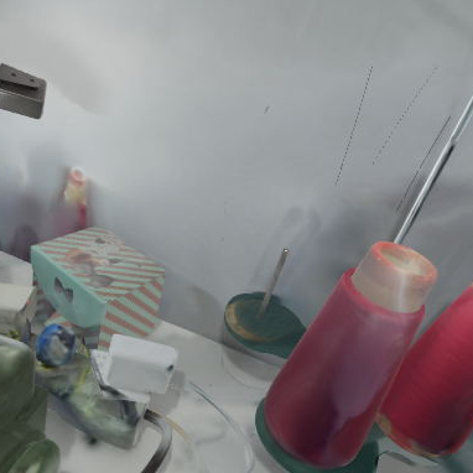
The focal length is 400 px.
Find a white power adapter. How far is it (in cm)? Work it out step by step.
Location: (149, 362)
Edge pixels: (122, 399), (135, 338)
Size in pixels = √((135 - 122)² + (399 - 338)²) = 62 px
Real size ≈ 6.3 cm
Distance = focal length · real size / size in pixels = 400 · 6.3 / 62 = 40.6 cm
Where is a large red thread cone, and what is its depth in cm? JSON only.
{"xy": [471, 365], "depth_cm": 30.1}
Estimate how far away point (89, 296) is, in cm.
43.0
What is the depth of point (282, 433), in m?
0.308
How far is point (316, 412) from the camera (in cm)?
28.5
